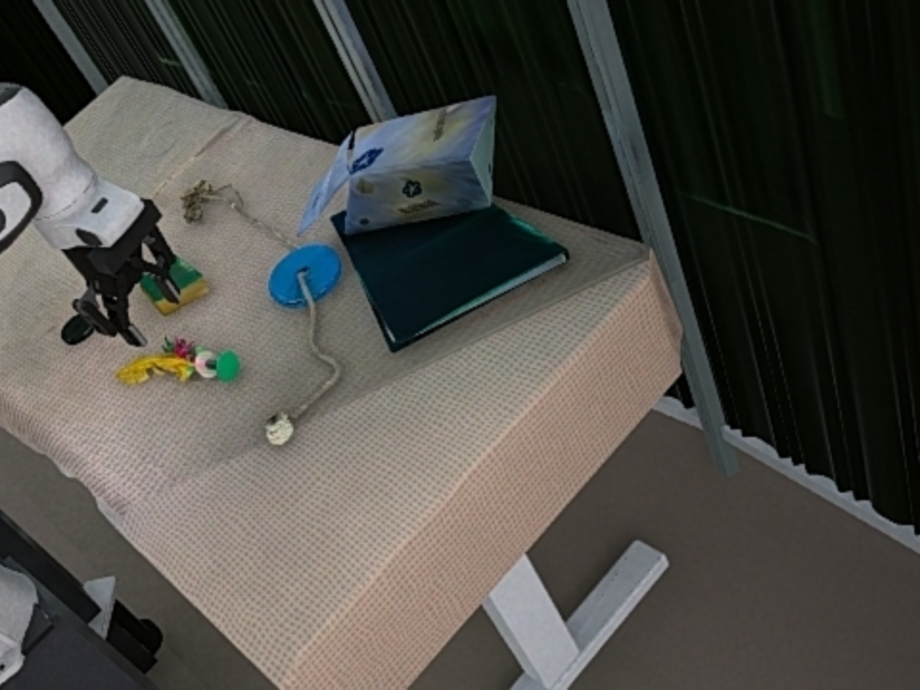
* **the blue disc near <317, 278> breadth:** 0.1 m
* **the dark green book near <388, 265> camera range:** 1.4 m
